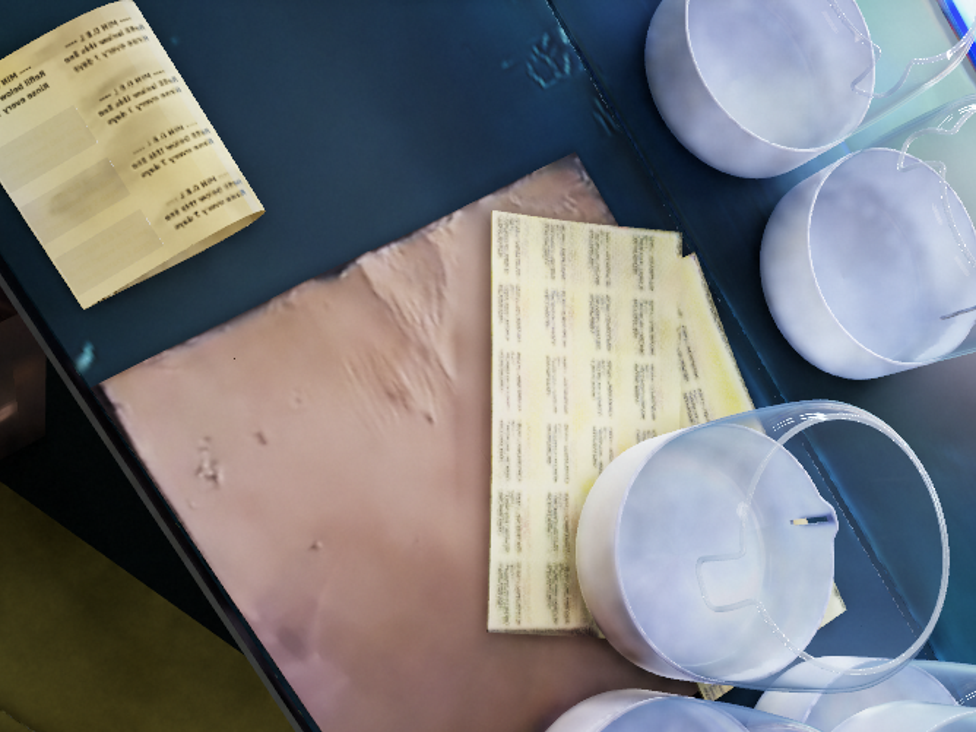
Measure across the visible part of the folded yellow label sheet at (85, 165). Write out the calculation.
True size: about 12.4 cm
Edges: (18, 208), (194, 98)
Apparent size = sqrt((194 - 18)^2 + (208 - 98)^2) = 208 px
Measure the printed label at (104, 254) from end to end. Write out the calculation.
True size: about 6.0 cm
Edges: (65, 278), (151, 227)
Apparent size = sqrt((151 - 65)^2 + (278 - 227)^2) = 100 px
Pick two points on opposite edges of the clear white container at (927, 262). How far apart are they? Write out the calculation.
True size: about 16.6 cm
Edges: (888, 131), (975, 350)
Apparent size = sqrt((975 - 888)^2 + (350 - 131)^2) = 236 px
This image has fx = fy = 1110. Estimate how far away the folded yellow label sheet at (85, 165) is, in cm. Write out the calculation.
Depth = focal length * true size / apparent size = 1110 * 12.4 / 208 = 66.2 cm
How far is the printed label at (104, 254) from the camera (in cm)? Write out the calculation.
Depth = focal length * true size / apparent size = 1110 * 6.0 / 100 = 66.6 cm
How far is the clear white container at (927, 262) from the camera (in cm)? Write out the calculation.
Depth = focal length * true size / apparent size = 1110 * 16.6 / 236 = 78.1 cm
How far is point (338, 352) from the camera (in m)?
0.735
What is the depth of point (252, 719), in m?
1.106
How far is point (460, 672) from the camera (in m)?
0.737
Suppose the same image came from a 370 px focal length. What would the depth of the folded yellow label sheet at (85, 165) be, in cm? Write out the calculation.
Depth = focal length * true size / apparent size = 370 * 12.4 / 208 = 22.1 cm
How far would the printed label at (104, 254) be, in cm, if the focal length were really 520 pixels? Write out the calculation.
Depth = focal length * true size / apparent size = 520 * 6.0 / 100 = 31.2 cm
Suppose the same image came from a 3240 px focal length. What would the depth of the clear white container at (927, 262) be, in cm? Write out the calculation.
Depth = focal length * true size / apparent size = 3240 * 16.6 / 236 = 227.9 cm
